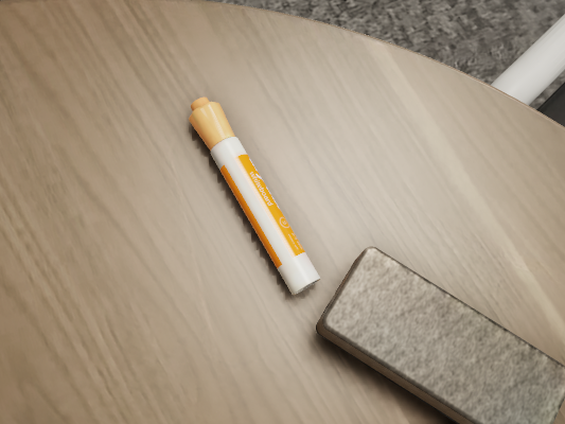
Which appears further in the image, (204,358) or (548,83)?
(548,83)

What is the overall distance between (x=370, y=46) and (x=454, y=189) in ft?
0.334

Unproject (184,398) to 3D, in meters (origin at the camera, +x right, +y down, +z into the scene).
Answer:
(-0.050, 0.096, 0.382)

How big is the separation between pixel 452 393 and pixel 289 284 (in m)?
0.099

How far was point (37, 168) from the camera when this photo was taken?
408 millimetres

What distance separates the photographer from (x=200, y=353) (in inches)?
15.31

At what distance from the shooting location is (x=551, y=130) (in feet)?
1.455

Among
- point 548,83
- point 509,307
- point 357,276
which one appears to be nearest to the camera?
point 357,276

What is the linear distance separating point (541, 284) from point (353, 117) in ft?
0.476

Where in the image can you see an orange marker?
(280, 235)

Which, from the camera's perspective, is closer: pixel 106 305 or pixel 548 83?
pixel 106 305

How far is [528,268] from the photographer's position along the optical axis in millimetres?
418

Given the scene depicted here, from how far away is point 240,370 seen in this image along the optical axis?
15.29 inches

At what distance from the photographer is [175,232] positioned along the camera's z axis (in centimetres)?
40.5

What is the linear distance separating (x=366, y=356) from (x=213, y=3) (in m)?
0.229

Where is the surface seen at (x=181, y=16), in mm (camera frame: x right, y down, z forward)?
(-60, -117, 441)

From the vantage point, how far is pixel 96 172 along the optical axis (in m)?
0.410

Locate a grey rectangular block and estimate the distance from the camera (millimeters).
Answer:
[420,329], 373 millimeters

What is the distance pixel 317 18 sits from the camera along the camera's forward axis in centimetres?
126.5
